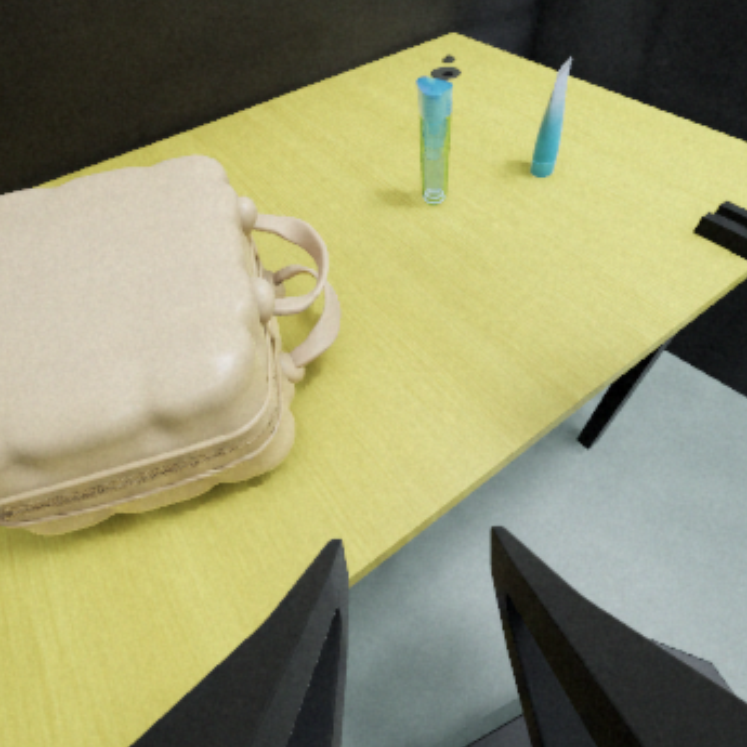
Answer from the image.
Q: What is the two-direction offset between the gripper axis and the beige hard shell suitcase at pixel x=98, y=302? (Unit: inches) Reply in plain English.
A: Shift it 8.2 inches to the left and 0.5 inches up.
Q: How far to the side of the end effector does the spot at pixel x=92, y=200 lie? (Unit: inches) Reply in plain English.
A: Maybe 10.4 inches to the left.
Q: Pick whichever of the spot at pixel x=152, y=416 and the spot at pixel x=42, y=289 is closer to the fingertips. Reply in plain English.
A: It would be the spot at pixel x=152, y=416.
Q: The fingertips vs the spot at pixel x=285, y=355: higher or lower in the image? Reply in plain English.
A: The fingertips are lower in the image.
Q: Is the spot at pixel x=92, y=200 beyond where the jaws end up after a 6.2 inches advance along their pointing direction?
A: yes
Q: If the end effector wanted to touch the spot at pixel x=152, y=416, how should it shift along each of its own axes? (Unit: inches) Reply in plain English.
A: The TCP reaches the spot at pixel x=152, y=416 after a tool-frame translation of 6.0 inches to the left, 1.8 inches down and 6.2 inches forward.
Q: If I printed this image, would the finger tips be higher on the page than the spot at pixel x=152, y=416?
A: No.
